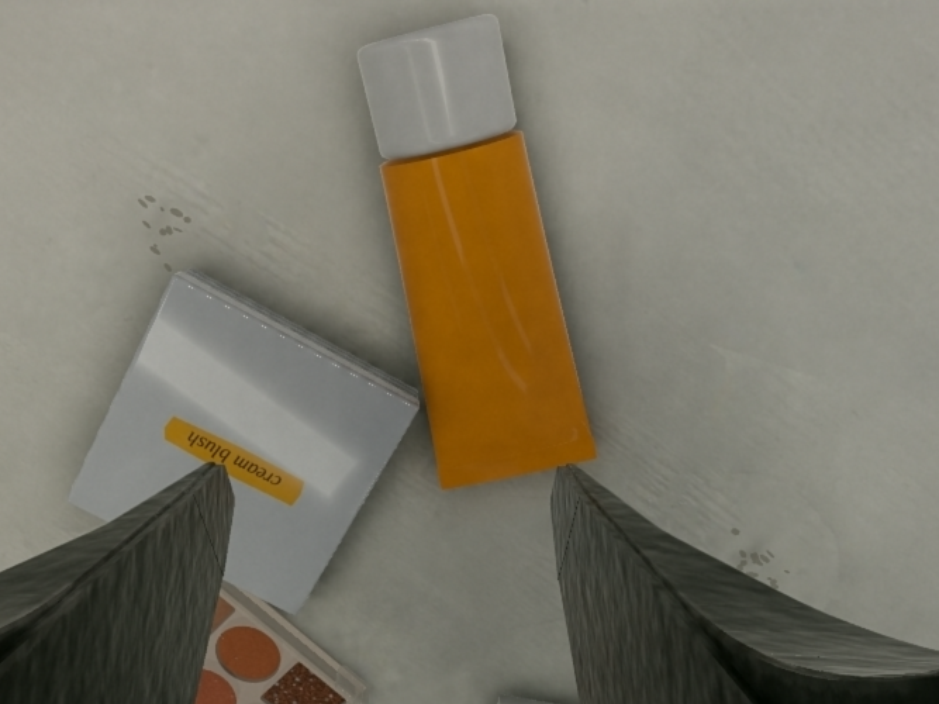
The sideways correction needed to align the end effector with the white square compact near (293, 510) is 2.7 centimeters left.
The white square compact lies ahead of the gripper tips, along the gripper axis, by 4.5 centimeters.
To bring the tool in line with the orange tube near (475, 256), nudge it right.
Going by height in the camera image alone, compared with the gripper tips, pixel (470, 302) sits higher.
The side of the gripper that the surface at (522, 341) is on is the right.
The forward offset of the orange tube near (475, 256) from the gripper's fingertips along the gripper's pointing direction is 7.7 centimeters.
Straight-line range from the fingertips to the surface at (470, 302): 8.4 centimeters.
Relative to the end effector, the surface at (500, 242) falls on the right.
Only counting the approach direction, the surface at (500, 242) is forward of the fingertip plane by 7.9 centimeters.
